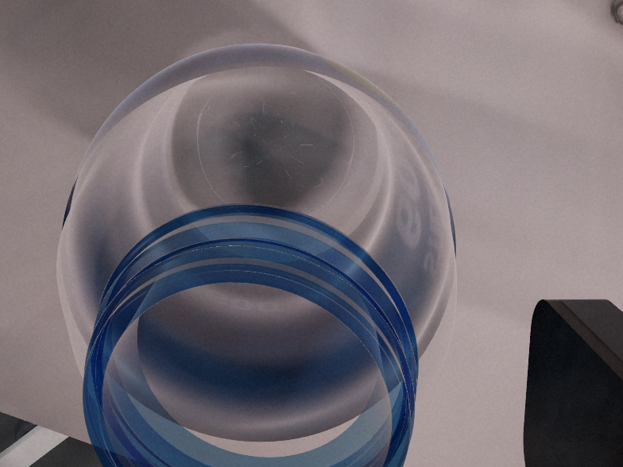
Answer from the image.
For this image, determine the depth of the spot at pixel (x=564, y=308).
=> 0.086 m
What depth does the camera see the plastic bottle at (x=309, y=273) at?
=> 0.084 m
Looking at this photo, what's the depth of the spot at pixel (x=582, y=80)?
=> 0.289 m
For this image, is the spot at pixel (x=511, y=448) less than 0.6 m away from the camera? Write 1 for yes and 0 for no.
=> 1
